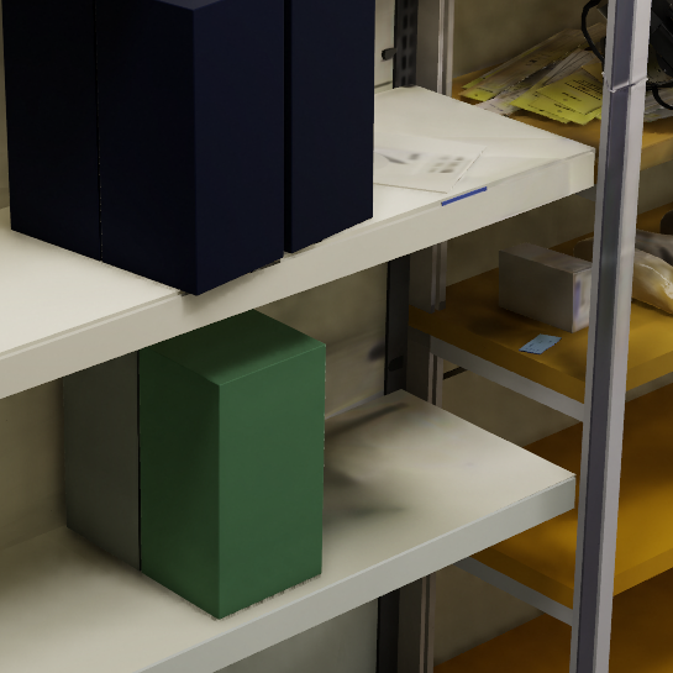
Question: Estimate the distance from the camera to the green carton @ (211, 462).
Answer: approximately 3.0 m

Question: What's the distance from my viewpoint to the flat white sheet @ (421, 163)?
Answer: approximately 3.1 m

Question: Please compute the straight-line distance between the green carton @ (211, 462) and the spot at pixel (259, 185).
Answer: approximately 0.3 m

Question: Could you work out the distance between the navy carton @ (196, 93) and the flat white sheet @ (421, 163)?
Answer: approximately 0.5 m

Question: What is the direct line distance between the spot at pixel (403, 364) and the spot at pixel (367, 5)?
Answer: approximately 0.8 m

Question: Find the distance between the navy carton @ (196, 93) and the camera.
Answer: approximately 2.7 m

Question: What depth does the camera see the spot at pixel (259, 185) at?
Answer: approximately 2.8 m

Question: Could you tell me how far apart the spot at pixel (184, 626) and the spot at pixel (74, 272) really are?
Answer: approximately 0.4 m

